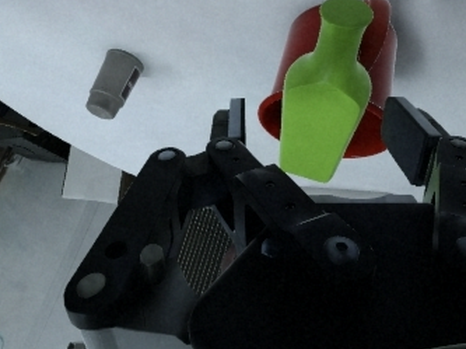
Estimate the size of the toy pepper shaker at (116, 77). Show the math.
True size ≈ 7.5 cm
Edges: (97, 116), (129, 53)
Size in pixels = √((129 − 97)² + (116 − 53)²) = 71 px
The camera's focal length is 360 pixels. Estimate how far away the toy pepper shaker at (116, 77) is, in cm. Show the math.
Depth = focal length × true size / size in pixels = 360 × 7.5 / 71 = 38.0 cm
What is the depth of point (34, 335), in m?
1.248
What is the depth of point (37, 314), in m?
1.296
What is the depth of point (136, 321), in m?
0.072
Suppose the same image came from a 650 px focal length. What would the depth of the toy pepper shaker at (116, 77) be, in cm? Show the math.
Depth = focal length × true size / size in pixels = 650 × 7.5 / 71 = 68.7 cm
